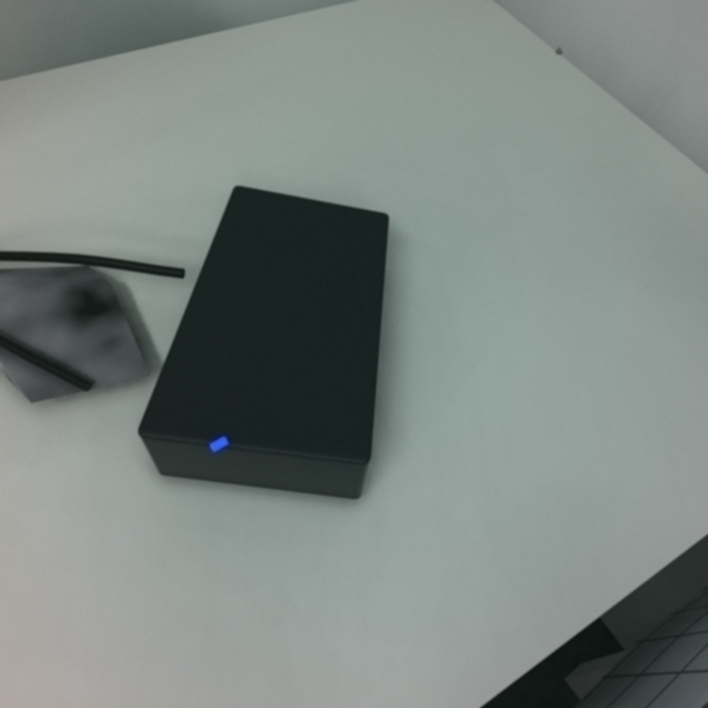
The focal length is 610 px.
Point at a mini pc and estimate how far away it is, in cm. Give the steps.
Location: (246, 369)
Opposite edges: (177, 327), (379, 352)
Size in pixels = √((379 - 177)² + (352 - 327)²) = 204 px
Real size ≈ 11.8 cm
Distance from the camera = focal length × real size / size in pixels = 610 × 11.8 / 204 = 35.3 cm
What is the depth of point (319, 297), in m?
0.371
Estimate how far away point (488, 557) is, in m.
0.352
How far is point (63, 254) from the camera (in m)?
0.383
